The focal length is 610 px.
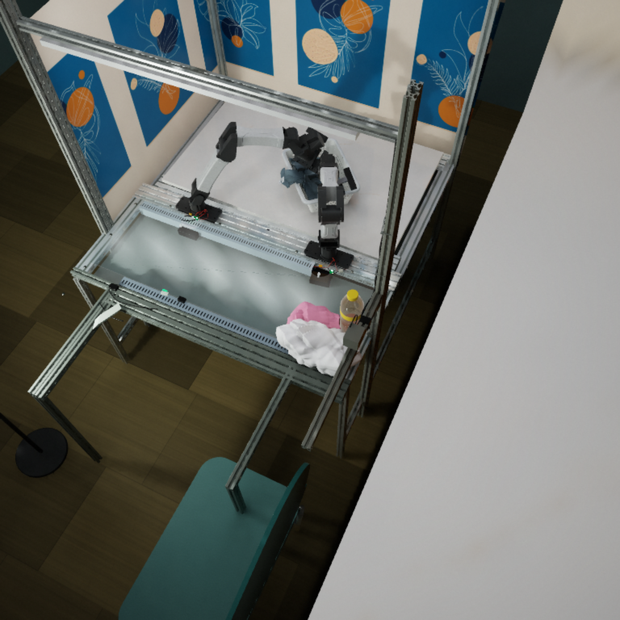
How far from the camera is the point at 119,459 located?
9.466 ft

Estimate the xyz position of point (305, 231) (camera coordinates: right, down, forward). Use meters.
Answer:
(-0.019, -0.333, 2.603)

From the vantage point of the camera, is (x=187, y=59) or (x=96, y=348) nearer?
(x=187, y=59)

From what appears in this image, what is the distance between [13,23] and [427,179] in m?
1.707

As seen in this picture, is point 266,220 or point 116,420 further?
point 116,420

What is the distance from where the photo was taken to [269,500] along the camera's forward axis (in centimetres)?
233.4

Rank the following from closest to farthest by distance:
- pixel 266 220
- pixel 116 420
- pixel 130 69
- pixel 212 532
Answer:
pixel 130 69 < pixel 212 532 < pixel 266 220 < pixel 116 420

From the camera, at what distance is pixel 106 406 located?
3029 millimetres

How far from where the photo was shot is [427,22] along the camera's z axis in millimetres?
2387

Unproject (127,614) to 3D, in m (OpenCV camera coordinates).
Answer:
(-0.633, 1.056, 2.130)

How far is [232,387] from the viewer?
307.8cm

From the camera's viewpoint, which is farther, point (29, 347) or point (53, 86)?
point (29, 347)

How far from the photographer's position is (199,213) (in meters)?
2.635

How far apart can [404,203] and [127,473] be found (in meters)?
1.760

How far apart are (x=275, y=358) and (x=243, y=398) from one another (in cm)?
82.6

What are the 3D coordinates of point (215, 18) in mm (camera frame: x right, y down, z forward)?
(-430, -1319, 2787)

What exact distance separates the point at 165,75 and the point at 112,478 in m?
1.888

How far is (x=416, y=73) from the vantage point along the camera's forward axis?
258.4 centimetres

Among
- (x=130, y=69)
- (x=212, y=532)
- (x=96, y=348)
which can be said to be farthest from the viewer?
(x=96, y=348)

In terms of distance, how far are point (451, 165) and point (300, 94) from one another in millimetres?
802

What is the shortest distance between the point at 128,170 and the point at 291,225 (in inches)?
28.97

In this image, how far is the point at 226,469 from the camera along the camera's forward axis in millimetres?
2398

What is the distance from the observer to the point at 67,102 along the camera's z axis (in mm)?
2152
